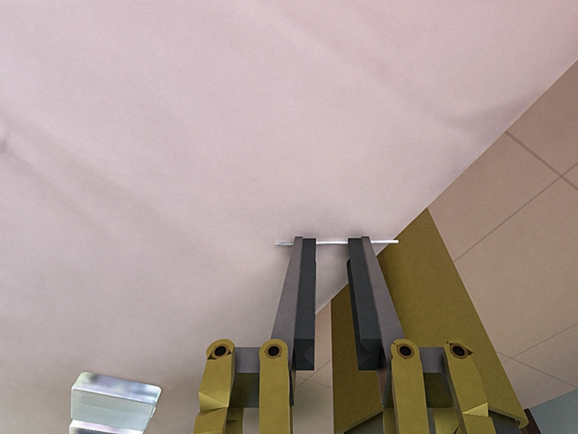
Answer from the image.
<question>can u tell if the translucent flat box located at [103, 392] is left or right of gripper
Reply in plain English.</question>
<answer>I'd say left.</answer>
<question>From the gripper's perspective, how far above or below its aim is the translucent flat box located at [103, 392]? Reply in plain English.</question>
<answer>Jog 15.4 centimetres down.</answer>
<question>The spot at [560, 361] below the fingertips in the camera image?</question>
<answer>Yes.</answer>
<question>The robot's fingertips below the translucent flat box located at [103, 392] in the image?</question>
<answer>No.</answer>
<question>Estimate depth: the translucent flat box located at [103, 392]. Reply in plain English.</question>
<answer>I'd estimate 26.2 centimetres.</answer>
